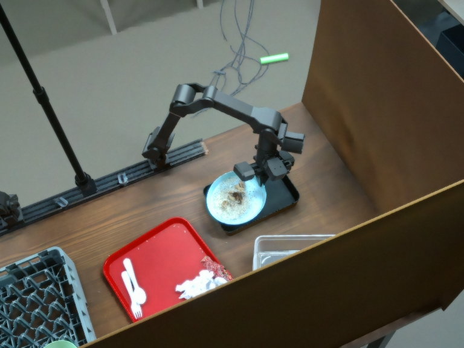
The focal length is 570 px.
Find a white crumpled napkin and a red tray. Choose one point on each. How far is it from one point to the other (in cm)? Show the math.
White crumpled napkin: pixel (205, 278), depth ≈ 165.6 cm
Red tray: pixel (171, 266), depth ≈ 171.3 cm
Offset across the image ≈ 10.8 cm
Depth offset = 171.3 − 165.6 = 5.7 cm
Total distance = √(offset across the image² + depth offset²) = √(10.8² + 5.7²) = 12.2 cm
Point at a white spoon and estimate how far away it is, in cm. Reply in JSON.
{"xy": [139, 296], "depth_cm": 166.5}
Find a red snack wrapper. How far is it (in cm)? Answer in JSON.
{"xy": [209, 267], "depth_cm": 169.4}
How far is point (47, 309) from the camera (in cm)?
166.6
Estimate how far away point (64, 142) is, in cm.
165.9
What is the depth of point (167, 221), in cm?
178.0
